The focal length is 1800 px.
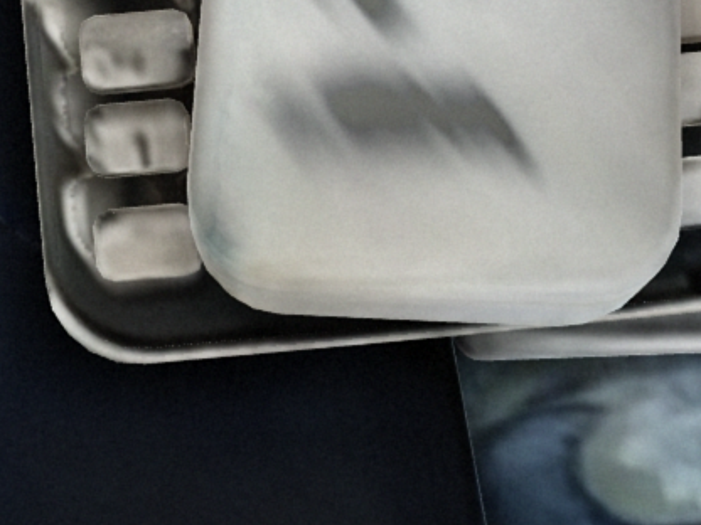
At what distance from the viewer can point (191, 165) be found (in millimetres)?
166

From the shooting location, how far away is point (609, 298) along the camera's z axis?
0.17 meters

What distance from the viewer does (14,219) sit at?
20.6 centimetres

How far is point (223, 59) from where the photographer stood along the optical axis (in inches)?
6.57

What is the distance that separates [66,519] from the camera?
203mm

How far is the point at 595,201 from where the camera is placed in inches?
6.49

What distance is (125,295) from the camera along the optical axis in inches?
7.67

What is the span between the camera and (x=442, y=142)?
0.17 metres

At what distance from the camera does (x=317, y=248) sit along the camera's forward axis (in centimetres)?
16.3
